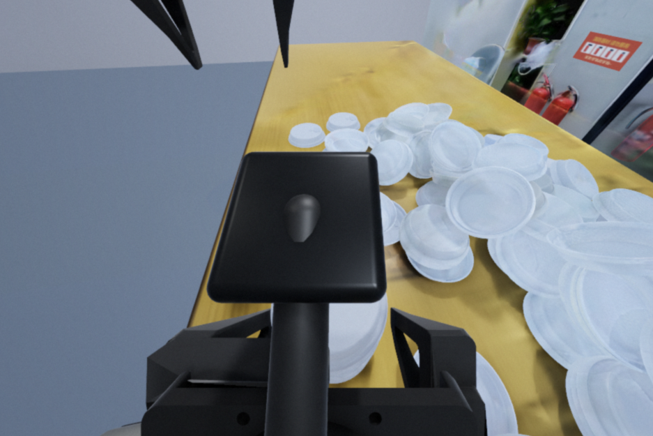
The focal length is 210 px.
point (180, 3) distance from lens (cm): 20.6
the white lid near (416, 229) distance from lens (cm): 25.5
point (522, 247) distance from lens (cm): 24.2
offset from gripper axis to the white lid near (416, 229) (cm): right by 9.4; up by 5.1
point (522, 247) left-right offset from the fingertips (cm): right by 21.0
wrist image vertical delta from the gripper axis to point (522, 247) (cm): up by 3.3
